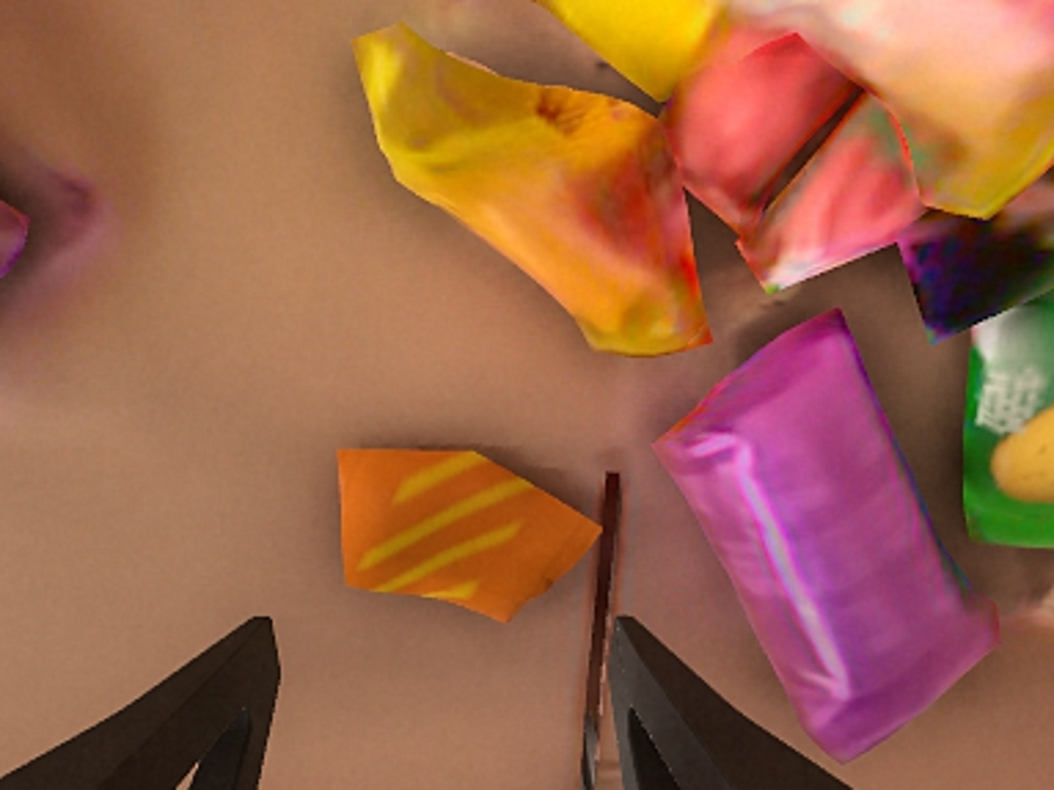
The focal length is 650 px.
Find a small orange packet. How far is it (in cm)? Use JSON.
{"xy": [480, 521], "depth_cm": 12.6}
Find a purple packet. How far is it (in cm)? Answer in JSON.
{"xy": [829, 560], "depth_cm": 11.8}
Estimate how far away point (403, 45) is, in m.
0.082
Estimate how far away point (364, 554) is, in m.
0.125
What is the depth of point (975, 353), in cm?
11.5
